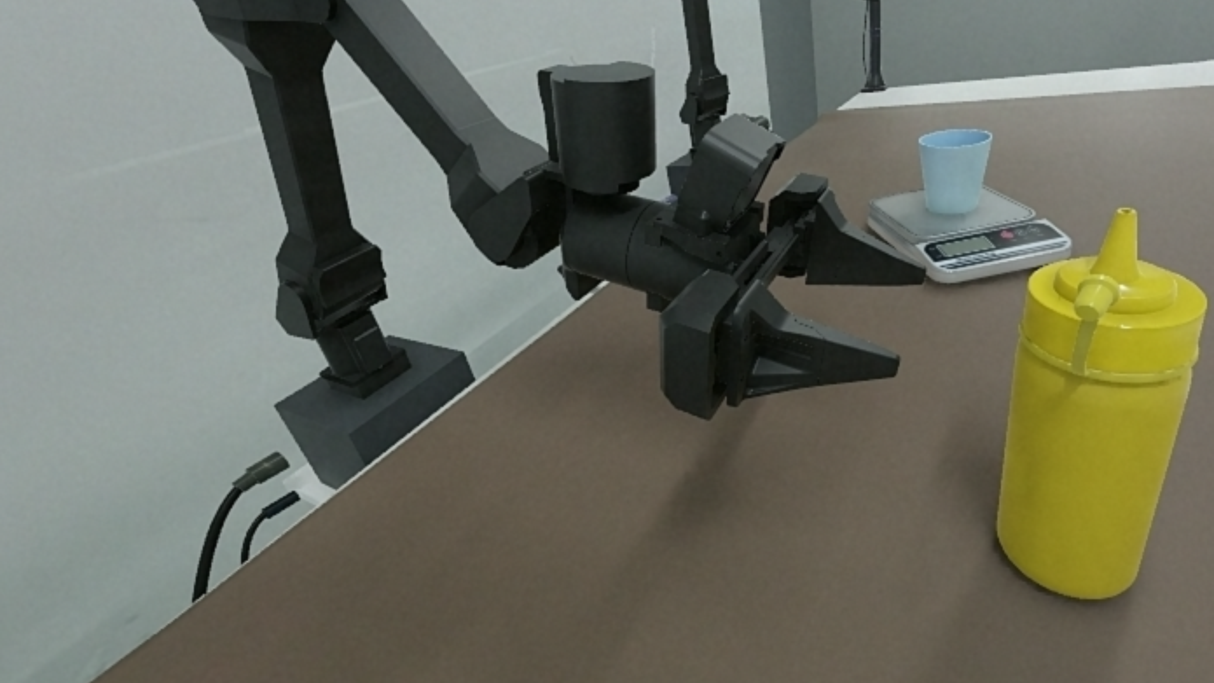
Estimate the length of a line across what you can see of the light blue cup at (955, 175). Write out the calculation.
Actual span ≈ 10.6 cm
Edges: (955, 129), (955, 214)
Span in pixels = 214 - 129 = 85 px
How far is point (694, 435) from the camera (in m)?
0.454
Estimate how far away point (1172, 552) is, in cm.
30.9
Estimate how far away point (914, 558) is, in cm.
33.2
